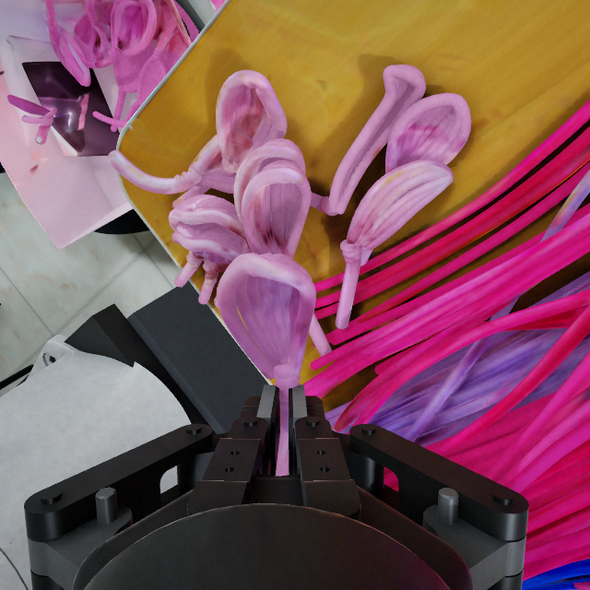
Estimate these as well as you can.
Operator: distance the crimson pink strand at pixel (522, 192) and the hot pink strand at pixel (548, 256)
Give it in inches.
Robot: Approx. 1.7 in
Operator: What's the distance to the spot at (171, 175) from the camera position, in inches?
Robot: Approx. 12.6 in
Operator: Need depth of the crimson pink strand at pixel (522, 192) from the camera. Give it in inches.
Robot: Approx. 9.4 in
Operator: How far away does the light pink petal at pixel (388, 198) sit from the point where this was shot, in inches?
Robot: Approx. 9.7 in
Operator: Estimate the real-world distance between the spot at (215, 584) and the light pink petal at pixel (388, 198). Give it in inches.
Robot: Approx. 8.3 in
Operator: How far into the scene is the hot pink strand at pixel (548, 256), counting from the camera, in inches?
Robot: Approx. 8.3 in
